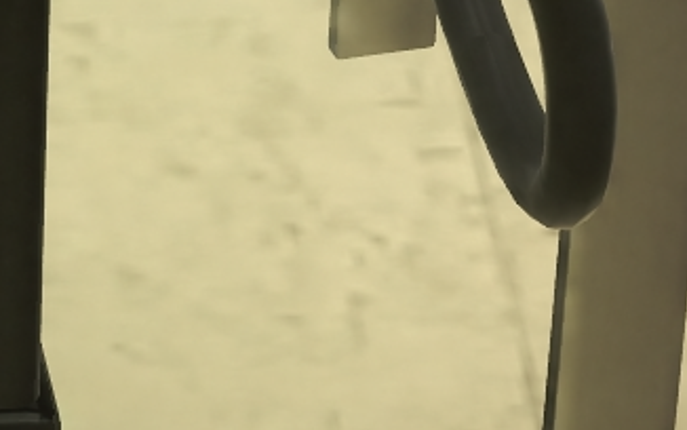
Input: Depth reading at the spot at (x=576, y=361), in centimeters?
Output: Roughly 87.7 cm.
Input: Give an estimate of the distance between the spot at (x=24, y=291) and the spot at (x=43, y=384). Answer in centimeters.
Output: Roughly 2.2 cm in a straight line.
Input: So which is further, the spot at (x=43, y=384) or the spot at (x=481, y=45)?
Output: The spot at (x=43, y=384), it's more distant.
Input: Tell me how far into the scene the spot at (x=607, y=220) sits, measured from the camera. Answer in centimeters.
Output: The spot at (x=607, y=220) sits about 86.6 cm away.
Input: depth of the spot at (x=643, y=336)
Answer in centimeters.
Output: I'd say 87.8 cm.
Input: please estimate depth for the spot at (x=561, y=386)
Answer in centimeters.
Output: About 87.9 cm.
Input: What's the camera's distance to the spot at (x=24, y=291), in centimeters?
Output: Depth: 91.4 cm.
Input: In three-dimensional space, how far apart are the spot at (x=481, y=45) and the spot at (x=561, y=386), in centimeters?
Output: 32.6 cm
